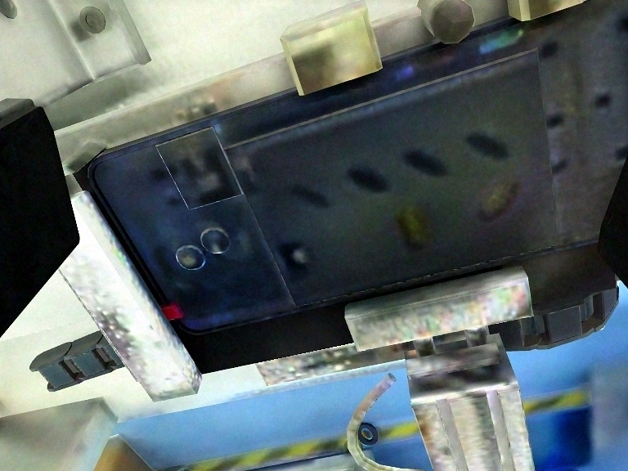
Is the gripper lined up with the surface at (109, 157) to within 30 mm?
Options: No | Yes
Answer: No
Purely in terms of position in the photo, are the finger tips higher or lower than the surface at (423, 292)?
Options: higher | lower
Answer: higher
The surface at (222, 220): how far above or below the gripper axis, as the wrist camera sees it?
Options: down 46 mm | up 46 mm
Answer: down 46 mm
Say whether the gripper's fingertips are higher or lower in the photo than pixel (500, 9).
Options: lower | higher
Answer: lower
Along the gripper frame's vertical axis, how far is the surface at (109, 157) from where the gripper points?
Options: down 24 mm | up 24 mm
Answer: down 24 mm
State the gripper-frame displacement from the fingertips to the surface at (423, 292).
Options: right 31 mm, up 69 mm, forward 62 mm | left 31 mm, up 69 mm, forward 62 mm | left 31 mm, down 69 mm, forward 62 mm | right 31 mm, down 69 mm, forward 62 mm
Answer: right 31 mm, down 69 mm, forward 62 mm
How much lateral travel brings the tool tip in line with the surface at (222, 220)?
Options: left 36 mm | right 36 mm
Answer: left 36 mm
